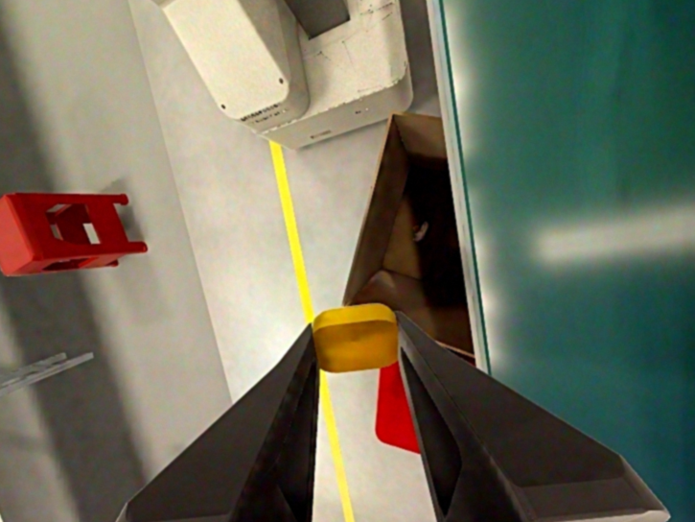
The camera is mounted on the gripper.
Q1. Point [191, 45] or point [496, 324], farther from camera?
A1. point [191, 45]

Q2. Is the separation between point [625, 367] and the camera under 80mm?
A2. no

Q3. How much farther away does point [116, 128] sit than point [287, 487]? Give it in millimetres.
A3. 1215mm

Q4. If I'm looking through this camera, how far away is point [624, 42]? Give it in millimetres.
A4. 103mm

